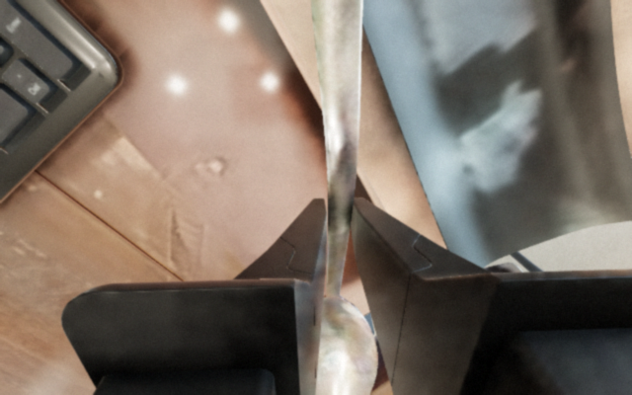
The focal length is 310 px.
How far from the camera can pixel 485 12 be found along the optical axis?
148 mm

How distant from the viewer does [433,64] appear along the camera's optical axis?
0.518 feet

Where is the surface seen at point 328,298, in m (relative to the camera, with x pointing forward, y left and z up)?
(0.136, -0.005, -0.044)

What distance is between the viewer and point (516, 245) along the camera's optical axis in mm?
191

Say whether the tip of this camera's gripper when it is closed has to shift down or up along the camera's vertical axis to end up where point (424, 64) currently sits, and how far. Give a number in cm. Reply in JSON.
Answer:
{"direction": "up", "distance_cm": 7.2}

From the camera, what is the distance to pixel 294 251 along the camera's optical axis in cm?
7.1

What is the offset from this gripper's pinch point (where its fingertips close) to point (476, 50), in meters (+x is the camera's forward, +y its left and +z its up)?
(0.044, -0.074, 0.079)

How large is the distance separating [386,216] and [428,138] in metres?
0.097

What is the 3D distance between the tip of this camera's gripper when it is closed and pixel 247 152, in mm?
98

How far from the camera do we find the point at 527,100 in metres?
0.166

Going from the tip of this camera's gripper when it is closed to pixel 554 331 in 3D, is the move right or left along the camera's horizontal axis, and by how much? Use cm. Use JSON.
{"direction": "right", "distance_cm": 2.5}

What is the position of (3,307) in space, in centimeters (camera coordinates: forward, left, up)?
(24.4, 24.5, -8.6)

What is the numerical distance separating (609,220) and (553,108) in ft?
0.241

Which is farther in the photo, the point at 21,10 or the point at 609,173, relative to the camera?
the point at 609,173

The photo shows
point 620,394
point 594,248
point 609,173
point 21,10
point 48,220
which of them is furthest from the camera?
point 594,248

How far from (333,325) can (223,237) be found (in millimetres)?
109

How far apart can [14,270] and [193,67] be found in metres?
0.206

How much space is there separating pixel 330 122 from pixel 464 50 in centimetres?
11.0

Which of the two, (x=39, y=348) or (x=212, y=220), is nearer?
(x=212, y=220)

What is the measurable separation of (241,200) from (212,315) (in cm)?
17.2

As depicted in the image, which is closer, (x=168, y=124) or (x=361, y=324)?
(x=361, y=324)

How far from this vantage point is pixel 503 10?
0.485 feet

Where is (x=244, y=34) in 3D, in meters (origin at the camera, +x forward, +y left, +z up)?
(0.161, 0.037, 0.085)

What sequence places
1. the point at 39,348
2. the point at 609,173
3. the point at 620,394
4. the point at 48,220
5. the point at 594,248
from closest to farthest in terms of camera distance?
1. the point at 620,394
2. the point at 609,173
3. the point at 48,220
4. the point at 39,348
5. the point at 594,248

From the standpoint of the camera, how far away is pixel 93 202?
204 millimetres

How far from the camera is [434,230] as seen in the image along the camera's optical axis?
0.212 m

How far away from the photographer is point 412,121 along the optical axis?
162 mm
